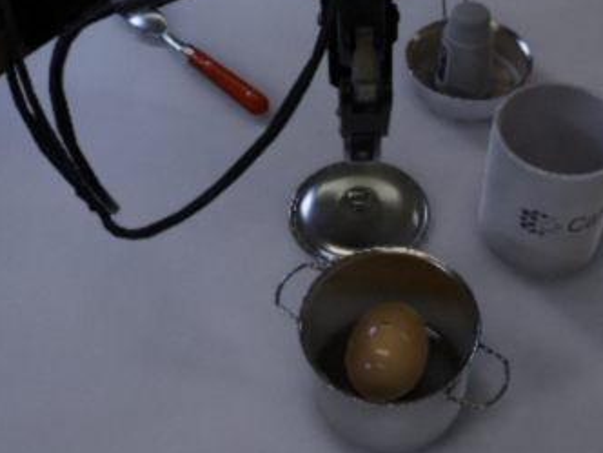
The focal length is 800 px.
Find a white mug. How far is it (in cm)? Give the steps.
Position in the image: (551, 162)
Edge pixels: (517, 269), (592, 89)
Size in the image = sqrt((592 - 517)^2 + (269 - 89)^2) = 195 px
Physical size ≈ 12.3 cm
Depth = focal length * physical size / size in the image = 800 * 12.3 / 195 = 50.5 cm
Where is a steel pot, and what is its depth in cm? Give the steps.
Position in the image: (318, 308)
Edge pixels: (347, 254), (438, 436)
Size in the image = sqrt((438 - 347)^2 + (436 - 254)^2) = 203 px
Physical size ≈ 10.9 cm
Depth = focal length * physical size / size in the image = 800 * 10.9 / 203 = 43.0 cm
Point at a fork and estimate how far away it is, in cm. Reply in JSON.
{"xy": [231, 86], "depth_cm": 61.8}
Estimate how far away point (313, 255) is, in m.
0.53
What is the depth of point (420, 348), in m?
0.44
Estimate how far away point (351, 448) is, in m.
0.44
